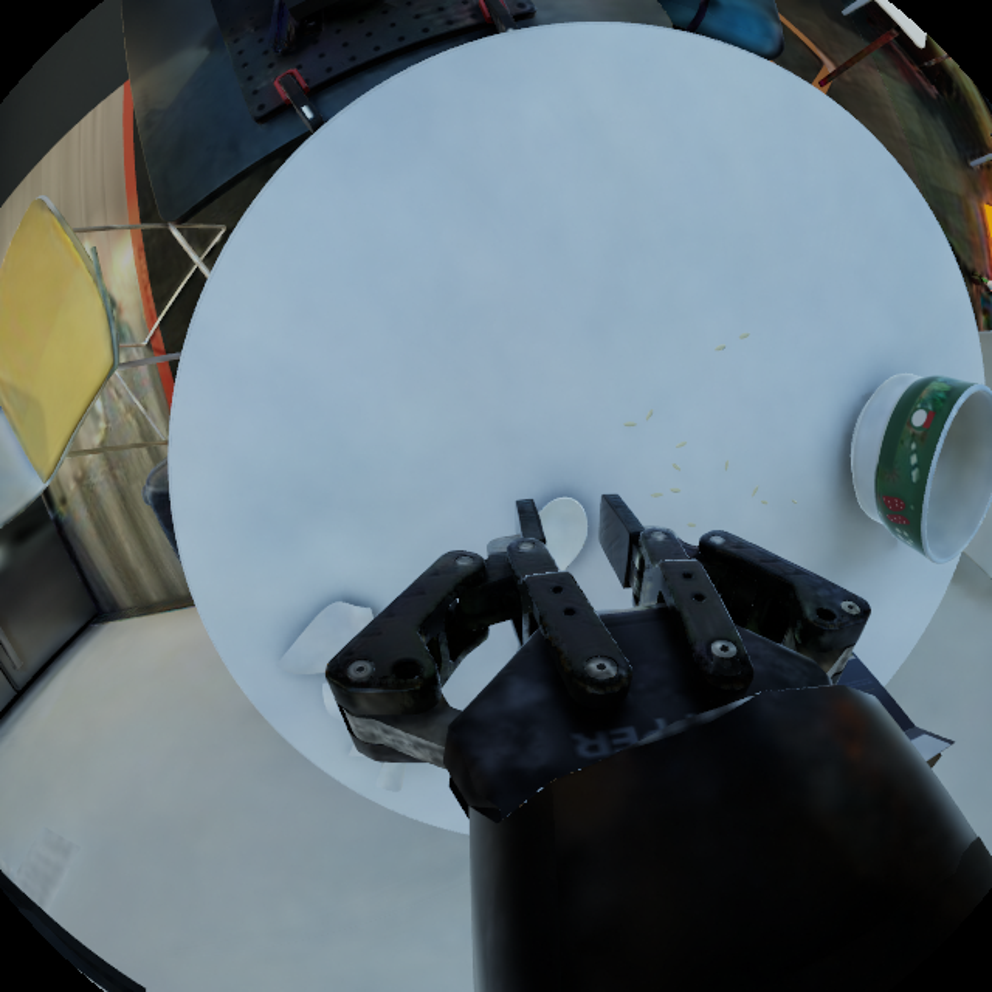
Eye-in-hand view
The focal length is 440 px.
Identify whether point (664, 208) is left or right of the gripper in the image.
right
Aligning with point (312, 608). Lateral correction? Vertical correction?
left 14.8 cm, down 9.7 cm
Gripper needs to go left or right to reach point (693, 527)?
right
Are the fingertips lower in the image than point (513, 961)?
no
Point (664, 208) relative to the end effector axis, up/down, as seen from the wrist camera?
up 14.7 cm
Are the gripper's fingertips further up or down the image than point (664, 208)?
down
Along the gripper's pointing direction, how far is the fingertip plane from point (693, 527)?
approx. 6.8 cm
